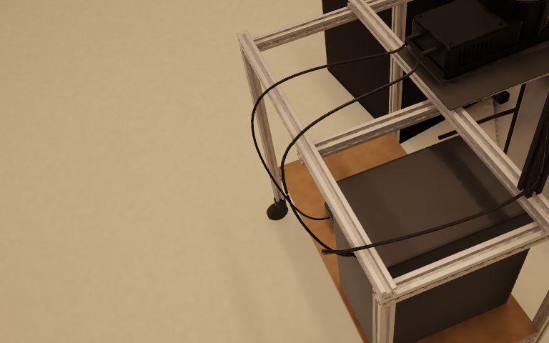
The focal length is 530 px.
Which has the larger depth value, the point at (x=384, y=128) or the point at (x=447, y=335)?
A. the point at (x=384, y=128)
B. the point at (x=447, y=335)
B.
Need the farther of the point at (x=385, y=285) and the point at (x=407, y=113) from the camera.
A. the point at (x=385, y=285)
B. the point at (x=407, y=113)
B.
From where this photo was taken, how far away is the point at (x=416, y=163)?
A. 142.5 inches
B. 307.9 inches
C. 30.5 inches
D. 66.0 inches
C.
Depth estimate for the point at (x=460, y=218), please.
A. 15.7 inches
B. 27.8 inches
B.
